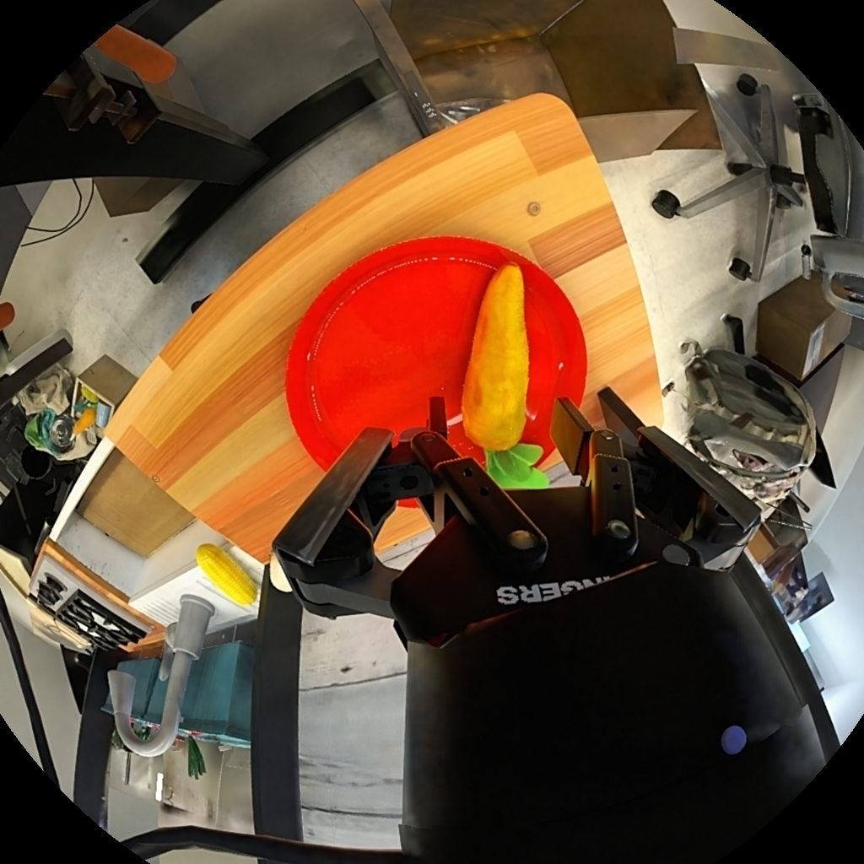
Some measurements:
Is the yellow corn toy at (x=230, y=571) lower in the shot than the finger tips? Yes.
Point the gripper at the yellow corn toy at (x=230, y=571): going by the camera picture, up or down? Down.
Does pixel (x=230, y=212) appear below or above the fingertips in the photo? In the photo, pixel (x=230, y=212) is above the fingertips.
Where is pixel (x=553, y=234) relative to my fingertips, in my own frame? Right: 1 inch; up: 4 inches; forward: 2 inches.
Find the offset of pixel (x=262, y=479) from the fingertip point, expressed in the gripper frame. Left: 6 inches; down: 3 inches; forward: 2 inches.
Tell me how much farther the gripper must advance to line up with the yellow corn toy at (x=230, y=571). 1 inch.
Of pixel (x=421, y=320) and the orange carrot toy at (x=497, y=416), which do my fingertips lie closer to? The orange carrot toy at (x=497, y=416).
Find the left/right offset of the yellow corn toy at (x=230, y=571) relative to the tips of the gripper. Left: 9 inches.
